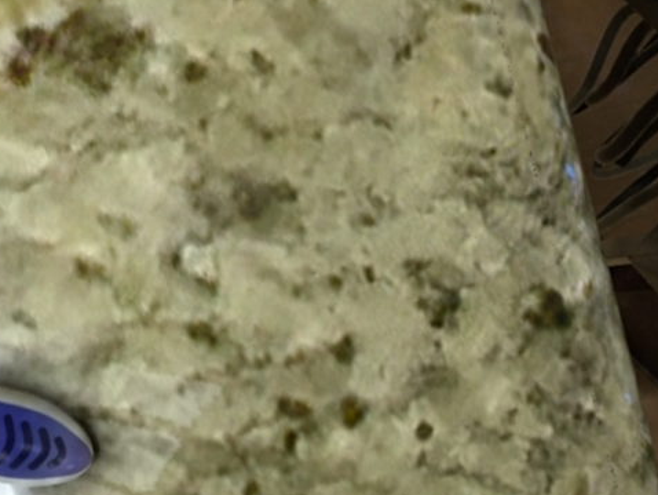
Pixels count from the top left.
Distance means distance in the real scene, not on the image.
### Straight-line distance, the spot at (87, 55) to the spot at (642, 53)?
~0.337 m

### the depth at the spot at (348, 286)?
~0.192 m

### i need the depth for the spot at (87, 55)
~0.193 m

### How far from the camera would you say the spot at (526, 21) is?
~0.201 m

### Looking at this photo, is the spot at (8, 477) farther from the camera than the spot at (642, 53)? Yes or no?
no

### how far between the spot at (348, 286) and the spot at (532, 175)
~0.042 m

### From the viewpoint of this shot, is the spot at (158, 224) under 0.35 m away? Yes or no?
yes

